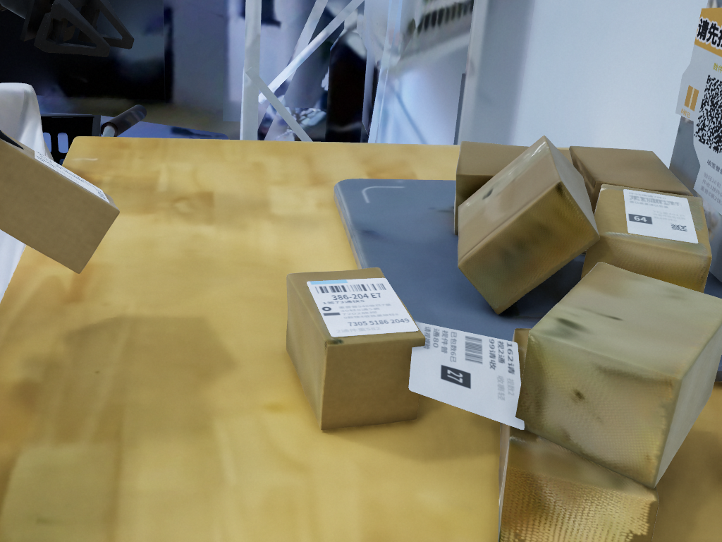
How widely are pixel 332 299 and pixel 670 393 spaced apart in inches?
12.26

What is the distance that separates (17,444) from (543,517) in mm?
408

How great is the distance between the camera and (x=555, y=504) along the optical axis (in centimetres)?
62.1

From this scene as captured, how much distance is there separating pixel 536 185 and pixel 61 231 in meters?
0.46

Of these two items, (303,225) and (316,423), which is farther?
(303,225)

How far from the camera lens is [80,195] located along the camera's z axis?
807mm

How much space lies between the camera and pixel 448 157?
4.736 ft

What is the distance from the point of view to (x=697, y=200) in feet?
3.32

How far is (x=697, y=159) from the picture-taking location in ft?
3.58

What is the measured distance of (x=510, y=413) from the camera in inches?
26.23

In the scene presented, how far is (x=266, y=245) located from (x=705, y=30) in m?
0.58

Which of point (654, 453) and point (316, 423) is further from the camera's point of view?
point (316, 423)

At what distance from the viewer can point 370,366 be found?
743mm

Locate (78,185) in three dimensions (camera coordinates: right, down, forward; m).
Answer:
(-0.253, -0.076, 0.809)

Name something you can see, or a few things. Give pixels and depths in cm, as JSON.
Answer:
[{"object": "brown parcel", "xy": [80, 214], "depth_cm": 81.1}]

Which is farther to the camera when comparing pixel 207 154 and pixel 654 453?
pixel 207 154

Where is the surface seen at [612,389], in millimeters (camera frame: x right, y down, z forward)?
(169, 80, 606)

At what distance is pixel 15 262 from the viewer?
43.18 inches
